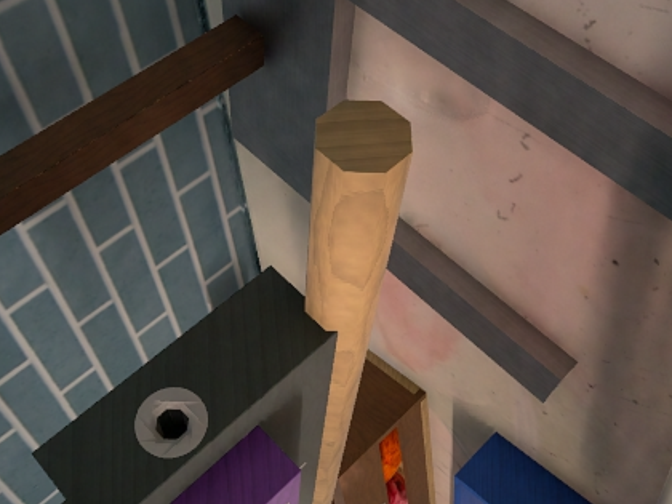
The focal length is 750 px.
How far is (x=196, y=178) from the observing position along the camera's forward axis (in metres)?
0.622

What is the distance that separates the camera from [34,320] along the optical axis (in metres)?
0.574

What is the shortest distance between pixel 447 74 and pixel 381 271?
0.211 meters

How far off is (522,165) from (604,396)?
149mm

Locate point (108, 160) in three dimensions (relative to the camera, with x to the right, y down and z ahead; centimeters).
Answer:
(-12.2, -4.9, 39.4)

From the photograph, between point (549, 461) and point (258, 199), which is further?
point (258, 199)

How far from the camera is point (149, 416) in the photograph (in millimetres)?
174

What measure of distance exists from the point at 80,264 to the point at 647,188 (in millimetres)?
429

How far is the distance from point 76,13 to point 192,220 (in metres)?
0.230

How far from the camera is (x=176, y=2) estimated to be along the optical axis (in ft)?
1.674

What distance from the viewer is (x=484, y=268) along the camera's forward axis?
17.10 inches

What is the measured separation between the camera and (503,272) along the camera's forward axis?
0.424m

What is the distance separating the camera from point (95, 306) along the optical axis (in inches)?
24.27

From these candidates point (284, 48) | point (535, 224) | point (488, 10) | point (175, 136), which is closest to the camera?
point (488, 10)

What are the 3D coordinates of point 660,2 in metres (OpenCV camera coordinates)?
(0.110, -0.085, 0.261)

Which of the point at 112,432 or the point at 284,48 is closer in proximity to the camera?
the point at 112,432

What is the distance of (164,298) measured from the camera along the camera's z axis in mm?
679

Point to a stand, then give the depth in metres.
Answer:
(258, 53), 0.432 metres
